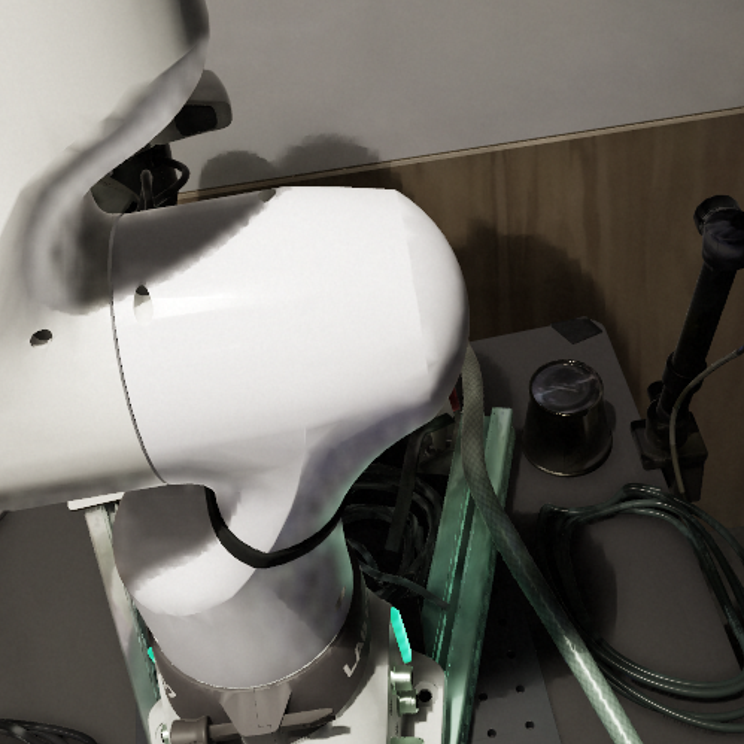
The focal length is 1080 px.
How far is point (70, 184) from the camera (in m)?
0.337
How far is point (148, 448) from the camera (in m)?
0.396
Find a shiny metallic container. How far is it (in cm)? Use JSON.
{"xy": [571, 422], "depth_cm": 81.0}
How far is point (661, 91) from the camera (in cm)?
119.0
